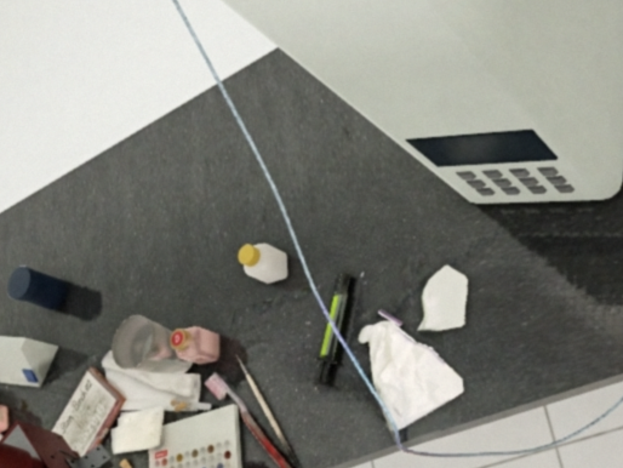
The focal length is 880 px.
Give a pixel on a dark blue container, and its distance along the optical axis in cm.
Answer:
(51,300), 138.0 cm

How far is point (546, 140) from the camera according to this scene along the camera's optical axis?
0.82 metres

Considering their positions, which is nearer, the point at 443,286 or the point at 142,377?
the point at 443,286

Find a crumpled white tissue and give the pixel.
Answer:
(416,392)

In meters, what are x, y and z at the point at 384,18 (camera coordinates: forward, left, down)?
(0.660, -0.054, -0.159)

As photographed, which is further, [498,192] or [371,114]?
[498,192]

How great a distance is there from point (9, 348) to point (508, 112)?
89.8 centimetres

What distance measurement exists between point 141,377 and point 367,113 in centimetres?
58.3

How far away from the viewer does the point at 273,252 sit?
1.14 m

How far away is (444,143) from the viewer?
0.87 meters

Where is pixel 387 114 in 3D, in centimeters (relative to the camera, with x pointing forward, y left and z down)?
(82.8, -7.1, -11.1)

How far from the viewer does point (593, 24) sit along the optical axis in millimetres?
857

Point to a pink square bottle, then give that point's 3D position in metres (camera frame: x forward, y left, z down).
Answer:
(205,341), at (1.159, 0.140, 0.142)

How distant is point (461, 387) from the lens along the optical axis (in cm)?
96.5

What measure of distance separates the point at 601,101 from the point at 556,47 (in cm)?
12.9

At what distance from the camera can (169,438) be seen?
3.847ft

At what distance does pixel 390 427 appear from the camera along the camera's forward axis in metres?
1.00

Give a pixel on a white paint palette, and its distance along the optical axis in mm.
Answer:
(206, 439), 1135 mm

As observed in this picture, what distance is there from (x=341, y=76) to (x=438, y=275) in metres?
0.34

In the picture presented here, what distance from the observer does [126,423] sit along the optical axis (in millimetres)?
1228

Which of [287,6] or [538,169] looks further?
[538,169]
